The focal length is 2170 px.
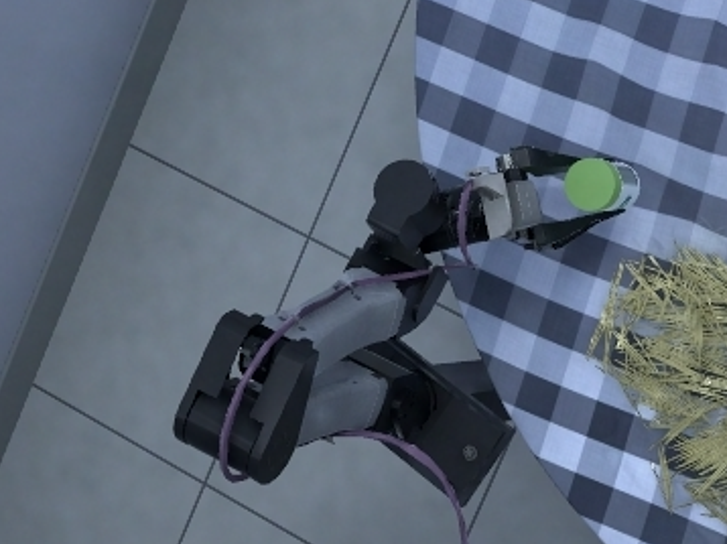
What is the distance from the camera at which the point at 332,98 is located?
311.3 centimetres

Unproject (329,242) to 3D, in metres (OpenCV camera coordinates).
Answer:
(-0.048, -0.042, 3.115)

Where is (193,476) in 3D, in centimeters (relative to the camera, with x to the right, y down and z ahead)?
(-25.0, 30.1, 320.7)

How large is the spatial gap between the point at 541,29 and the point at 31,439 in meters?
1.420

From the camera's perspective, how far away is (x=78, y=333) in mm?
3290

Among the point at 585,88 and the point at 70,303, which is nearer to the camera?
the point at 585,88

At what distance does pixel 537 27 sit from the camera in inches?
86.15

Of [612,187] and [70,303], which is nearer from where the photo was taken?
[612,187]

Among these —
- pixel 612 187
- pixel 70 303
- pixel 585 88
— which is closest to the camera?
pixel 612 187

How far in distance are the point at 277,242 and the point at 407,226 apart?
1175 millimetres

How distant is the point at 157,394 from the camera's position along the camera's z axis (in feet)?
10.607

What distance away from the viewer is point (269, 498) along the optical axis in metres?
3.156

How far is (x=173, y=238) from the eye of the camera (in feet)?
10.568

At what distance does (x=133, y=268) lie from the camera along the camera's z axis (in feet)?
10.663

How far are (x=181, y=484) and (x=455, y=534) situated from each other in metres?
0.441

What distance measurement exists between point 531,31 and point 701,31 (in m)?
0.185

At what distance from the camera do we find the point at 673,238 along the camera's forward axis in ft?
6.990

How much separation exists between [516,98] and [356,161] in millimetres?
915

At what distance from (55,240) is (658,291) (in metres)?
1.299

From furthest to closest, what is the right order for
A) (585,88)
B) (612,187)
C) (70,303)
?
(70,303)
(585,88)
(612,187)

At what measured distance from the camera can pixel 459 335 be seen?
3032 mm

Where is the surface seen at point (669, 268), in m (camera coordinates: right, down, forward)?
(0.301, -0.003, 2.132)

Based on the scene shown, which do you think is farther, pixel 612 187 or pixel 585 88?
pixel 585 88
